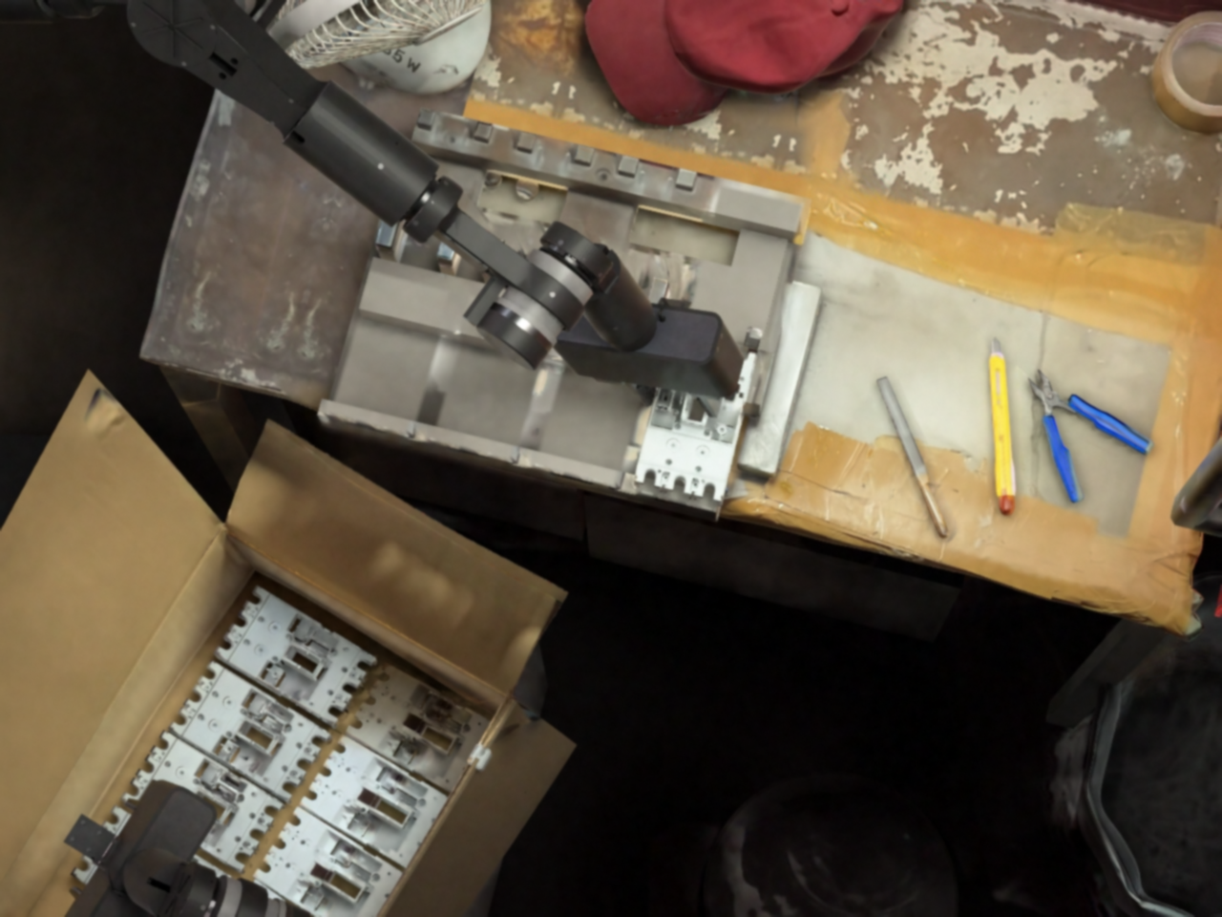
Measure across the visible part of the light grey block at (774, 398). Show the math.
Real size ≈ 17.2 cm
Endpoints: (755, 473), (805, 283)
Size in pixels = √((805 − 755)² + (473 − 283)²) = 196 px
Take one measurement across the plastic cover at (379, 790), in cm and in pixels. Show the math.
Real size ≈ 7.6 cm
Endpoints: (352, 837), (395, 765)
Size in pixels = √((395 − 352)² + (837 − 765)²) = 84 px
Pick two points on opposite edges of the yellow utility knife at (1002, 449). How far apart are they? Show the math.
Real size ≈ 15.8 cm
Endpoints: (994, 336), (1007, 515)
Size in pixels = √((1007 − 994)² + (515 − 336)²) = 179 px
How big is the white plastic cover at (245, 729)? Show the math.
Real size ≈ 10.9 cm
Endpoints: (198, 700), (297, 761)
Size in pixels = √((297 − 198)² + (761 − 700)²) = 116 px
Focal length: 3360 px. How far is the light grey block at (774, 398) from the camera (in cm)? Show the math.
Distance from the camera = focal length × real size / size in pixels = 3360 × 17.2 / 196 = 294.9 cm
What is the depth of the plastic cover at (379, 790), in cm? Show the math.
Distance from the camera = focal length × real size / size in pixels = 3360 × 7.6 / 84 = 304.0 cm
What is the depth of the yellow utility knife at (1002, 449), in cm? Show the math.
Distance from the camera = focal length × real size / size in pixels = 3360 × 15.8 / 179 = 296.6 cm
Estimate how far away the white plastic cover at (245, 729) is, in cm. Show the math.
Distance from the camera = focal length × real size / size in pixels = 3360 × 10.9 / 116 = 315.7 cm
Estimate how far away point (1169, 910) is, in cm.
319.3
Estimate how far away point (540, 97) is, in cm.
295.6
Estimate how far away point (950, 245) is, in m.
2.913
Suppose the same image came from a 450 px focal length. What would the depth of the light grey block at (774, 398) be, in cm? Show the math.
Distance from the camera = focal length × real size / size in pixels = 450 × 17.2 / 196 = 39.5 cm
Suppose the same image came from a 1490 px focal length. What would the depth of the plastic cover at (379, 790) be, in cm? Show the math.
Distance from the camera = focal length × real size / size in pixels = 1490 × 7.6 / 84 = 134.8 cm
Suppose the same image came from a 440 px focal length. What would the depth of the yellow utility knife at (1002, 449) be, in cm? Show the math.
Distance from the camera = focal length × real size / size in pixels = 440 × 15.8 / 179 = 38.8 cm
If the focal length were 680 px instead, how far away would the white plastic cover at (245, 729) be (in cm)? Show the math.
Distance from the camera = focal length × real size / size in pixels = 680 × 10.9 / 116 = 63.9 cm
